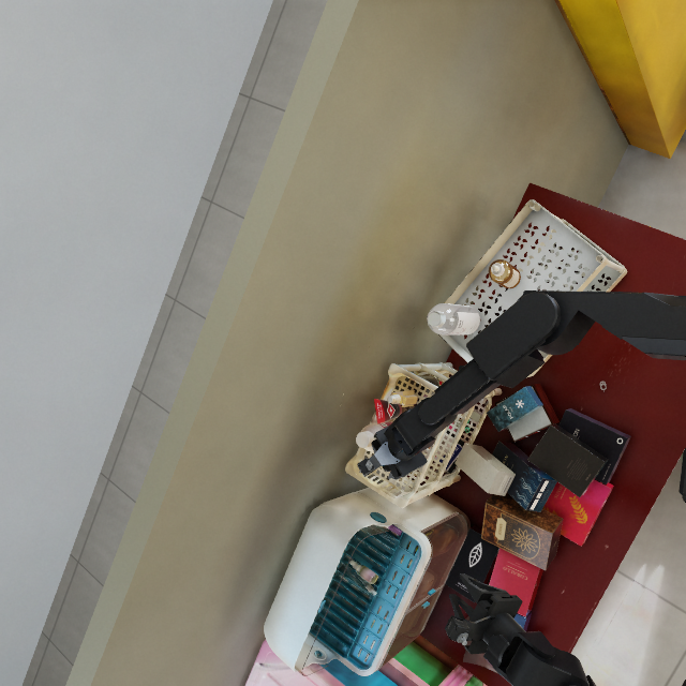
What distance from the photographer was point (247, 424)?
1.203 metres

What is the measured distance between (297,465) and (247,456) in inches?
7.95

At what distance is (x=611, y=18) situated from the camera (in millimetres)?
1375

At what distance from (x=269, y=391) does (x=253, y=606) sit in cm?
62.6

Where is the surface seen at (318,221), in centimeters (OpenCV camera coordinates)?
(-3.8, -19.3, 110.1)

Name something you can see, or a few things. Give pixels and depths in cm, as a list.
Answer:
- clear bottle [461,319]: 141.4 cm

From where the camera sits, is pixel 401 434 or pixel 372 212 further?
pixel 401 434

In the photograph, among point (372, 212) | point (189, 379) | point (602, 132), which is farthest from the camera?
point (602, 132)

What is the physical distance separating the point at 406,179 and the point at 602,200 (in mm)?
1366

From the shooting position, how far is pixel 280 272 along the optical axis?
3.545ft

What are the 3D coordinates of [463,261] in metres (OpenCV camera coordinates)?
(0.285, -0.194, 1.646)

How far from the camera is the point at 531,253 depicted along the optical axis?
1476 mm

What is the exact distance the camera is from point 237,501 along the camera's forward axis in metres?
1.295

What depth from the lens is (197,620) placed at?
4.536 ft

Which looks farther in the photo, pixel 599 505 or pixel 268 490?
pixel 599 505

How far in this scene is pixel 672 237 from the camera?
1589 millimetres

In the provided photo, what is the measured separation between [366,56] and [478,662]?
1.454m

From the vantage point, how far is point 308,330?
4.017ft
